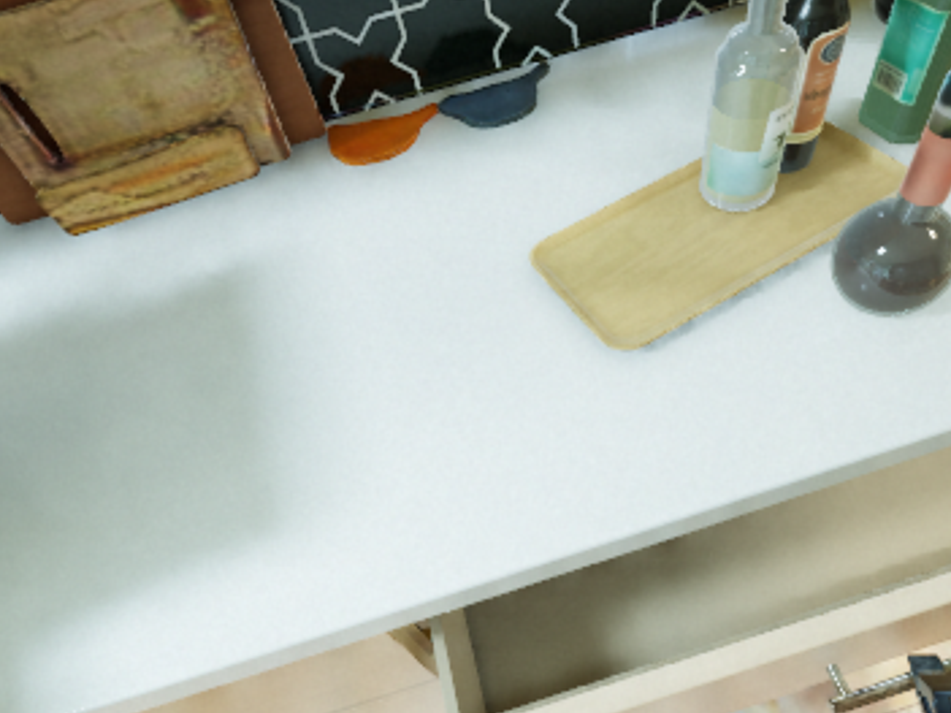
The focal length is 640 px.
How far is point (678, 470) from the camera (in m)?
0.48
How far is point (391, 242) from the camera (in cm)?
67.5
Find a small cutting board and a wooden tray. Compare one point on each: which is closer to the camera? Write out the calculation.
Small cutting board: at (196, 161), depth: about 74.2 cm
Wooden tray: at (629, 264), depth: about 60.0 cm
Comparison: 60.0 < 74.2
Answer: wooden tray
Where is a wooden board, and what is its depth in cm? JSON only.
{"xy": [166, 36], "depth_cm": 66.3}
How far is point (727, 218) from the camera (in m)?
0.62
